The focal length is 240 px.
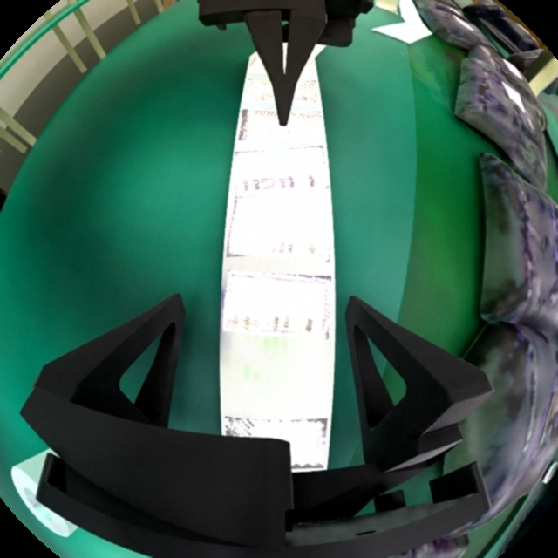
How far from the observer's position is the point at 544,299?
112mm

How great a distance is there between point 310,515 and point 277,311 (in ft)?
0.320

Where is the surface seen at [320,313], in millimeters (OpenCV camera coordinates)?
(22, 18, 128)

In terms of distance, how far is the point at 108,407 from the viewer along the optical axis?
5.2 centimetres

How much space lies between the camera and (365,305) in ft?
0.333

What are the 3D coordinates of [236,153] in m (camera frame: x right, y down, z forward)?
(-0.027, -0.081, 0.141)

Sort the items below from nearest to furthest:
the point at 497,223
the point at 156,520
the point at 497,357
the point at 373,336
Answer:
the point at 156,520 → the point at 373,336 → the point at 497,357 → the point at 497,223

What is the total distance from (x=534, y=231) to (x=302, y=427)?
0.237 meters

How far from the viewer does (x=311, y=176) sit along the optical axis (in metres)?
0.139

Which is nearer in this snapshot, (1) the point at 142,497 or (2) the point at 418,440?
(1) the point at 142,497

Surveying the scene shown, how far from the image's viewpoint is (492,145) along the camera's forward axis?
0.569ft

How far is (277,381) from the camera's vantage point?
12.3cm

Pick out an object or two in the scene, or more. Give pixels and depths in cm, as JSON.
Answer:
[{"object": "labelled black packet", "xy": [500, 113], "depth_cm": 14.5}, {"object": "white label backing strip", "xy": [305, 386], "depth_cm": 12.3}]

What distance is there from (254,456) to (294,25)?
0.173 m

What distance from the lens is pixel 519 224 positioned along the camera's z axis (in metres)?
0.128

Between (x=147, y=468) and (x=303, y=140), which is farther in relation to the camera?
(x=303, y=140)

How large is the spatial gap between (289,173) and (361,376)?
12.0cm

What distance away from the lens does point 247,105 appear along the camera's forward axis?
152 millimetres
